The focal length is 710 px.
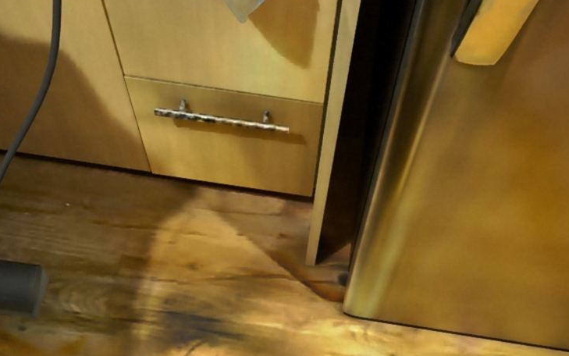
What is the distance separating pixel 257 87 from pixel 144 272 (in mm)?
479

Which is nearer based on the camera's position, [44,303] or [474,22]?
[474,22]

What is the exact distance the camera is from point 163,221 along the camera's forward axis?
136.4 centimetres

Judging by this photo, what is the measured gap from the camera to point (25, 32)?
3.263 ft

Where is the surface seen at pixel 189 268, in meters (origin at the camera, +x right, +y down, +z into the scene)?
(-0.177, 0.170, 1.318)

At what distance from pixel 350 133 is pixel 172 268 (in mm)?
461

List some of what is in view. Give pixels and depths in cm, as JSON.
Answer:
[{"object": "drawer", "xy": [183, 129], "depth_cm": 114.7}]

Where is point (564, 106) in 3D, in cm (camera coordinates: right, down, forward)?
(26.3, -6.7, 66.3)

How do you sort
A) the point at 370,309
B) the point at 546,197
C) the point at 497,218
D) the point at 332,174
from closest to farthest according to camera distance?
1. the point at 546,197
2. the point at 497,218
3. the point at 370,309
4. the point at 332,174

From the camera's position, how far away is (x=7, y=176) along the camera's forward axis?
4.599 ft

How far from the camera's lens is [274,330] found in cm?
126.5

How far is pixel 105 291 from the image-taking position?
1.29m

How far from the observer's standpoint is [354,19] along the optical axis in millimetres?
734

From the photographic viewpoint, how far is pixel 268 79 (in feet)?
3.27

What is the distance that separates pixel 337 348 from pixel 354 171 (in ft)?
1.20

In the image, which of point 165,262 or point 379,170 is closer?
point 379,170

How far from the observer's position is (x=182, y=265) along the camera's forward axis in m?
1.32

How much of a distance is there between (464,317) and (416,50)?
0.68 m
